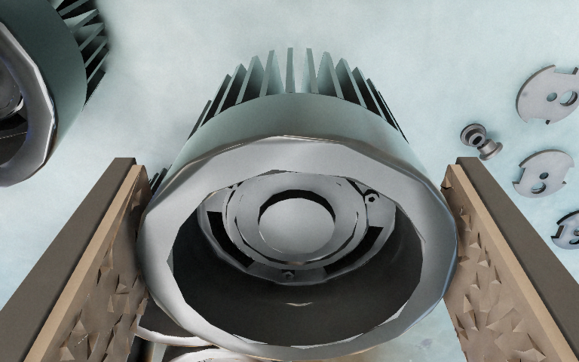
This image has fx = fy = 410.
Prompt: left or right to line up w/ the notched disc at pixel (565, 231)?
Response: Should be right.

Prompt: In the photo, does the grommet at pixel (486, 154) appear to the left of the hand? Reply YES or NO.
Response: NO.

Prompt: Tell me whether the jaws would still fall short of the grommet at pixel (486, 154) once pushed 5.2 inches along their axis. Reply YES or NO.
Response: NO.

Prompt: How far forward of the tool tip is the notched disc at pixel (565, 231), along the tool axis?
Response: Approximately 2.9 inches.

